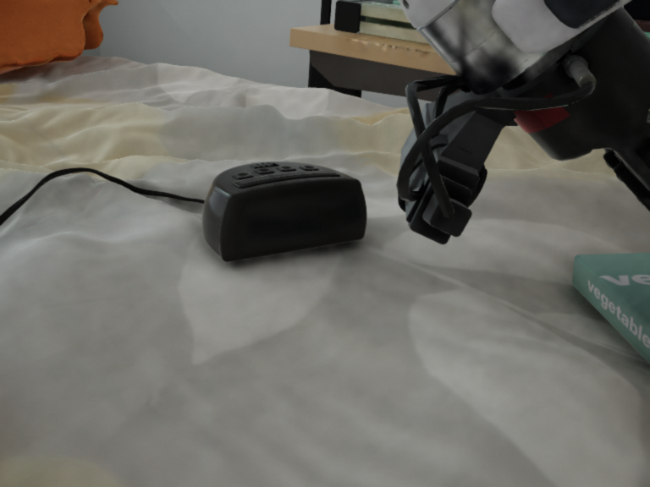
Compute the depth of the alarm clock at 334,212 in camera coordinates. (Unit: millimeters)
Answer: 539 mm
Does the black cord at 21,201 lie farther from the camera than point 644,359? Answer yes or no.
Answer: yes
Distance from point 127,303 to the black cord at 21,201 (millimeters)?
Answer: 140 mm
how far away is point 195,451 from the camera in this shot
(Unit: millimeters)
Answer: 361 mm
Tell me the distance from the camera to point 117,362. (Unit: millimeters)
Answer: 421 mm
Compare the depth of point 127,303 and point 537,410; which is closer to the camera?
Answer: point 537,410
how much further back is point 218,251 compared to point 554,393
(Unit: millimeters)
Answer: 125 mm
